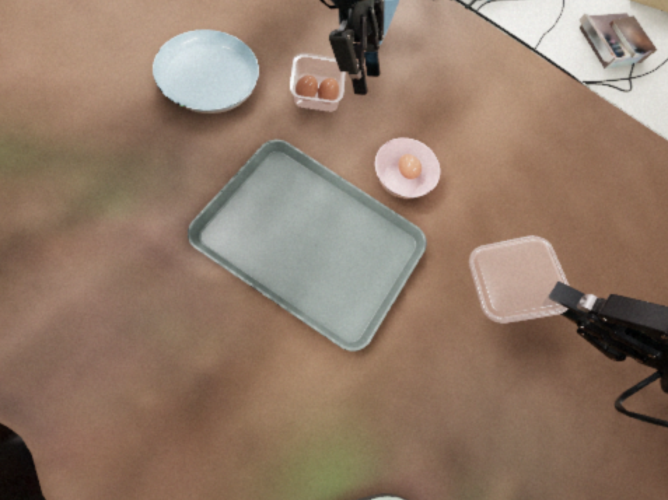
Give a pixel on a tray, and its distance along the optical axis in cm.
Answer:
(276,224), 58.3 cm

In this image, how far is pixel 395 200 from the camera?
0.621m

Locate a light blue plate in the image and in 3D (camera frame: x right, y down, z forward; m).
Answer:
(219, 72), at (-0.217, -0.341, 0.665)

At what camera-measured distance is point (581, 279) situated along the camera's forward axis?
603mm

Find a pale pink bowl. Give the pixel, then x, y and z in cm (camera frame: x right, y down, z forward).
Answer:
(429, 163), at (18.1, -16.1, 61.8)

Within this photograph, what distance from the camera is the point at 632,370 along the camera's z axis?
0.555 meters

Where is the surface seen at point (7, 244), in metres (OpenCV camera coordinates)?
(-0.497, -0.007, 0.538)

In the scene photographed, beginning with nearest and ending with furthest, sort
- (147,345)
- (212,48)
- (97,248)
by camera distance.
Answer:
(147,345) < (97,248) < (212,48)

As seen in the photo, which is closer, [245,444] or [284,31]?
[245,444]

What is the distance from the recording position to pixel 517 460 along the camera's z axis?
1.621 ft

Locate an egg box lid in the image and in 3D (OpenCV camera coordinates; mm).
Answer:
(506, 289), at (208, 48, 388)

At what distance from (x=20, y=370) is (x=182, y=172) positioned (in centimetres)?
36.9

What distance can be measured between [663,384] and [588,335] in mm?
75

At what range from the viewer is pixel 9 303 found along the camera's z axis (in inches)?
20.12

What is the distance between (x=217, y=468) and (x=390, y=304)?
34.0cm

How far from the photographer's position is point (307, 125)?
657mm

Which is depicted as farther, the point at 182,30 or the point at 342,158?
the point at 182,30

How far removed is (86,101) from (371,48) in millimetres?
515

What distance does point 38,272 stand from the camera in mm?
528

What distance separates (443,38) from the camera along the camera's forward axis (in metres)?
0.765

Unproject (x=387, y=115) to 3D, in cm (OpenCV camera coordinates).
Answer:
(11.2, -27.2, 68.2)
